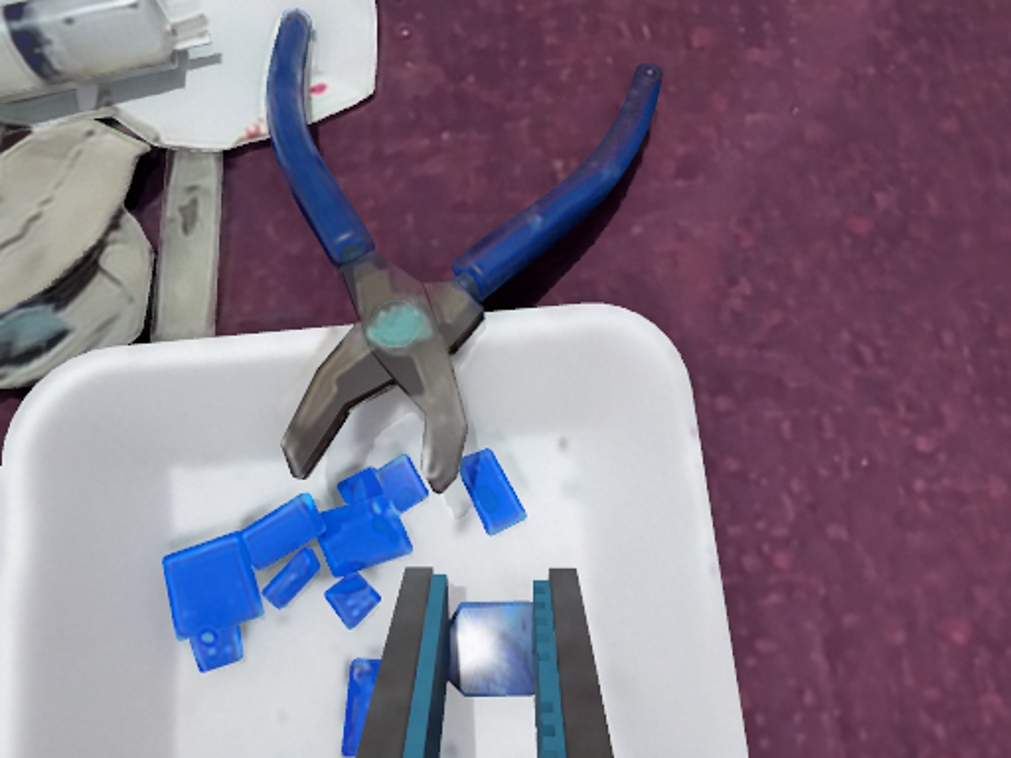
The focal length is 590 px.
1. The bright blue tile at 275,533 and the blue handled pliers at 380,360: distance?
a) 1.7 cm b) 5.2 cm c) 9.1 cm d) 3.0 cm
b
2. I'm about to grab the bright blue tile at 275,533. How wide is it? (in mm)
11 mm
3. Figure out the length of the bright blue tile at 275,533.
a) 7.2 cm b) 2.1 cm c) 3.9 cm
b
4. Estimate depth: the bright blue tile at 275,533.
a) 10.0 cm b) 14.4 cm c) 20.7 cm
b
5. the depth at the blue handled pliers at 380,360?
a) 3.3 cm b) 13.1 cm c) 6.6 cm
b
